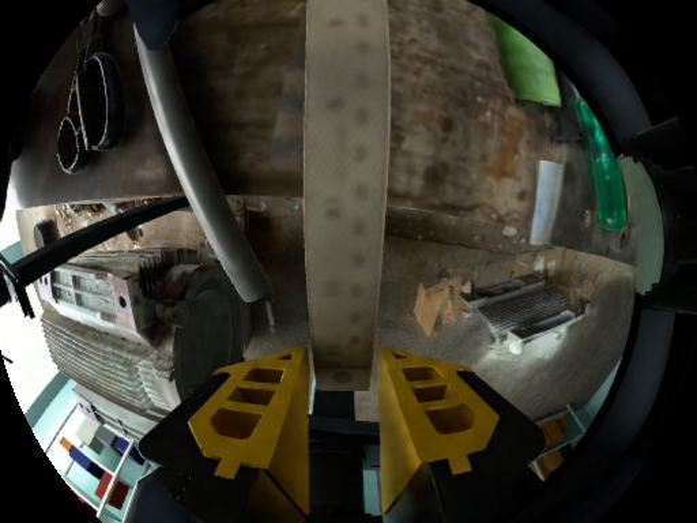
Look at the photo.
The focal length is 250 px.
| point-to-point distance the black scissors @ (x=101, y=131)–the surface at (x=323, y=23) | 15.9cm |
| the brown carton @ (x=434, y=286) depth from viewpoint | 116.0cm |
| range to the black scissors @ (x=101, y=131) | 8.5cm |
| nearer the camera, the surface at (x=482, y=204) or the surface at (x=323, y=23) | The surface at (x=323, y=23) |
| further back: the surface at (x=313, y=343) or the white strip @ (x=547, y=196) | The white strip @ (x=547, y=196) |
